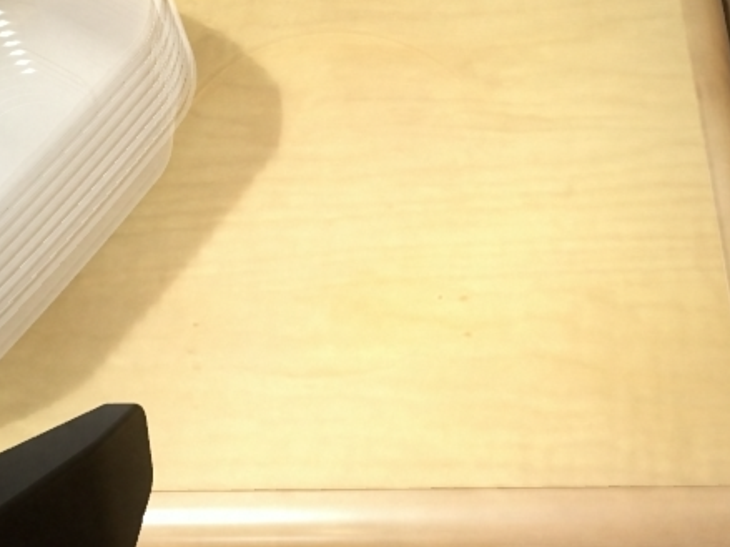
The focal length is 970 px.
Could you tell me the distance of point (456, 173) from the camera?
0.445 metres

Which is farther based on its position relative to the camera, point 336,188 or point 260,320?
point 336,188

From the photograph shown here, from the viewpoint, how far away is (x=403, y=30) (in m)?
0.487

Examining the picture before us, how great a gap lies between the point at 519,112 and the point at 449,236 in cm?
7.6

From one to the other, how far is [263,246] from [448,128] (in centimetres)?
10.4

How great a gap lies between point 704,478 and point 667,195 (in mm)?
129

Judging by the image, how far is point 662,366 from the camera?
39.4 centimetres

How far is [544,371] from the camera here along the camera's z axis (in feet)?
1.303

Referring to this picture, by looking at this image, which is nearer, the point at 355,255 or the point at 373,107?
the point at 355,255

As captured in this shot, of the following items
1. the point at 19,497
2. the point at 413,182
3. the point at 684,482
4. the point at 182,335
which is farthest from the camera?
the point at 413,182

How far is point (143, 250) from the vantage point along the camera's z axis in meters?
0.439

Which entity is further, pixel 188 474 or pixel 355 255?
pixel 355 255

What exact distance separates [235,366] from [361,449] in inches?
2.55

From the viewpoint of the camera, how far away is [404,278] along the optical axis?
0.422m

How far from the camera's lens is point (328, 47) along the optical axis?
486 millimetres

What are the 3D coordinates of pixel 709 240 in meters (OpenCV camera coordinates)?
(0.151, -0.015, 0.419)

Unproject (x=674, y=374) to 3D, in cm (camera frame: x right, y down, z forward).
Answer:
(12.6, 4.1, 39.2)

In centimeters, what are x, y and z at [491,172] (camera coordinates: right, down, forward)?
(5.8, -4.7, 44.4)

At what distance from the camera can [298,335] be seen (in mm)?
414

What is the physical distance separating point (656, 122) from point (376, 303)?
0.159 meters

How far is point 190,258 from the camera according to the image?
435mm

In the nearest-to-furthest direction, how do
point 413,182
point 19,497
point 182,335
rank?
1. point 19,497
2. point 182,335
3. point 413,182
